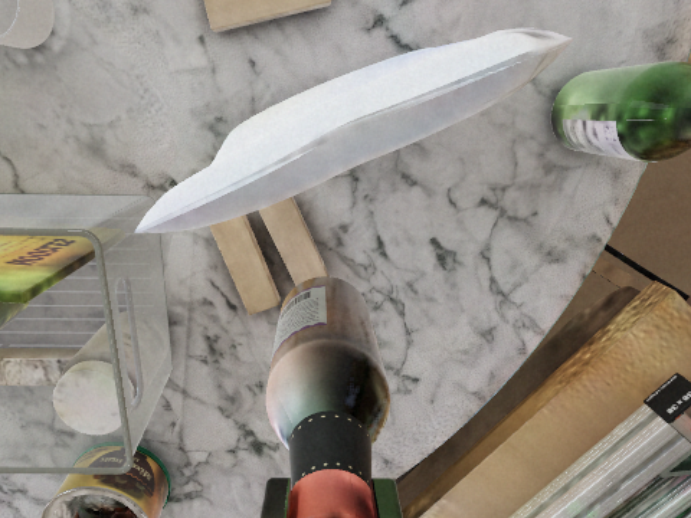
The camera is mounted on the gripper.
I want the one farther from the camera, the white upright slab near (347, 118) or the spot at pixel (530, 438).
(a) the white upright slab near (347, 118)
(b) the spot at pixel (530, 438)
b
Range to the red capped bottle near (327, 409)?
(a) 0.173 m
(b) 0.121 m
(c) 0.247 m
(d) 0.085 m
a
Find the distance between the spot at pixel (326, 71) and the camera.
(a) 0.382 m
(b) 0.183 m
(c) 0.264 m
a
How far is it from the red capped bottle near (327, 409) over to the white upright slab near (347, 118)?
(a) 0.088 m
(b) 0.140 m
a
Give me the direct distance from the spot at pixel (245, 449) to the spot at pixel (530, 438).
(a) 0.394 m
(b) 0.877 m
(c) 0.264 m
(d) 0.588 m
c
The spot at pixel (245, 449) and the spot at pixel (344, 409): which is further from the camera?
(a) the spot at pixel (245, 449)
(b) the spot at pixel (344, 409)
a
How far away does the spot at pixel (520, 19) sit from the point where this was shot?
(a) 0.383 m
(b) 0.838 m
a
